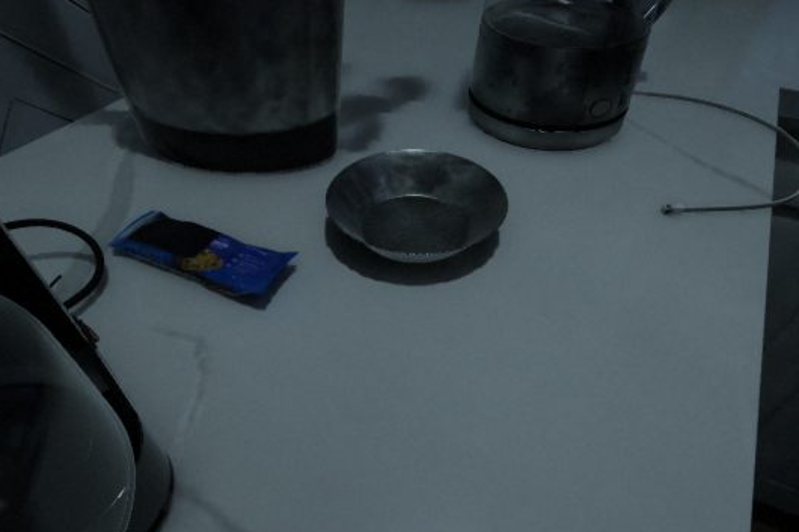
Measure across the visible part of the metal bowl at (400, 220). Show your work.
True span ≈ 13.3 cm
Edge pixels: (325, 205), (508, 205)
Span in pixels = 508 − 325 = 183 px
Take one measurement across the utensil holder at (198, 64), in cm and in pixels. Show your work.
True span ≈ 18.7 cm
Edge pixels: (110, 64), (342, 64)
Span in pixels = 342 − 110 = 232 px
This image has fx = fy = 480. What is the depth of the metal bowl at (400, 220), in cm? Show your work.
Depth = focal length × true span ÷ span in pixels = 480 × 13.3 ÷ 183 = 34.9 cm
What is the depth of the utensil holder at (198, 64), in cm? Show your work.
Depth = focal length × true span ÷ span in pixels = 480 × 18.7 ÷ 232 = 38.7 cm
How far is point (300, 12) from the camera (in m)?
0.340
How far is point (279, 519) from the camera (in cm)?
23.0
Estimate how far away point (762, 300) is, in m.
0.322
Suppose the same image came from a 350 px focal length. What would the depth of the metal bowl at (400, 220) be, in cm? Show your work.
Depth = focal length × true span ÷ span in pixels = 350 × 13.3 ÷ 183 = 25.4 cm
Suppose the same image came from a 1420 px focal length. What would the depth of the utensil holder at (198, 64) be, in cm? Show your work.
Depth = focal length × true span ÷ span in pixels = 1420 × 18.7 ÷ 232 = 114.5 cm
